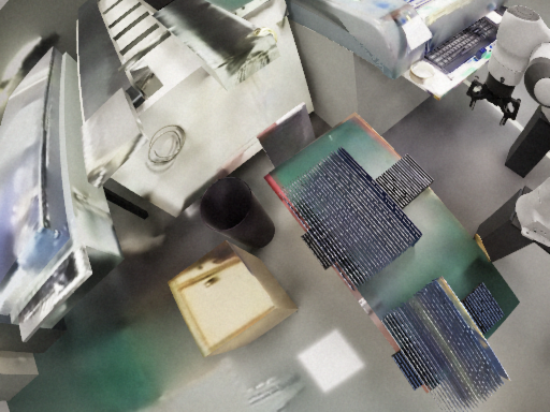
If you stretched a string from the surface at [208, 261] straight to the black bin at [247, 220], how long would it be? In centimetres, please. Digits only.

21.6

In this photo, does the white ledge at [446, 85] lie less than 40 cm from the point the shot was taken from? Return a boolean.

false

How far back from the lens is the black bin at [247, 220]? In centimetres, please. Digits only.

108.7

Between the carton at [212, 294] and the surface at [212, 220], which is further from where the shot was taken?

surface at [212, 220]

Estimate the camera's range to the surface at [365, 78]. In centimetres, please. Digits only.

95.7

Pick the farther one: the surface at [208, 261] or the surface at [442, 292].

surface at [208, 261]

